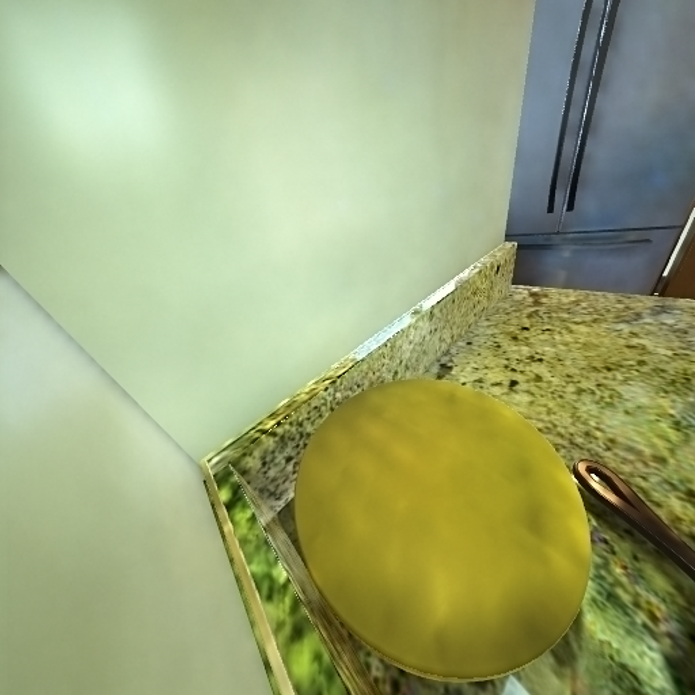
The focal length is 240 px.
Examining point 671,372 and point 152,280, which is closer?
point 152,280

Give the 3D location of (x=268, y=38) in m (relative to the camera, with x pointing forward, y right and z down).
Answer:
(0.160, -0.053, -0.205)

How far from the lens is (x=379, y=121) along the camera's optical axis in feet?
0.75

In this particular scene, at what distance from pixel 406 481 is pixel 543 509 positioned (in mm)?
79

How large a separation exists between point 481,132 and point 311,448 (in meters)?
0.46

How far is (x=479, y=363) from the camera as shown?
0.37 meters

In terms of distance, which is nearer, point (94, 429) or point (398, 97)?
point (94, 429)

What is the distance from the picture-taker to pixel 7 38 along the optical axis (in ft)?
0.34

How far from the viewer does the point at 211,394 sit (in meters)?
0.20

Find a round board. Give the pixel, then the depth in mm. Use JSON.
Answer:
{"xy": [449, 545], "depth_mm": 138}

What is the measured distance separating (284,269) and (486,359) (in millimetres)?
330

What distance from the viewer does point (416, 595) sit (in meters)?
0.12

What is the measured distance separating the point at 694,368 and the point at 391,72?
46.3 cm

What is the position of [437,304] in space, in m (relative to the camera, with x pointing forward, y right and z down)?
(0.353, 0.132, -0.063)

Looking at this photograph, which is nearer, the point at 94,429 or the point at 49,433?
the point at 49,433

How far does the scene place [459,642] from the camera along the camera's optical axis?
10.9 cm

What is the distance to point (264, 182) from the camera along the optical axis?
18.3 cm

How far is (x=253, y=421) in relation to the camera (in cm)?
23.6
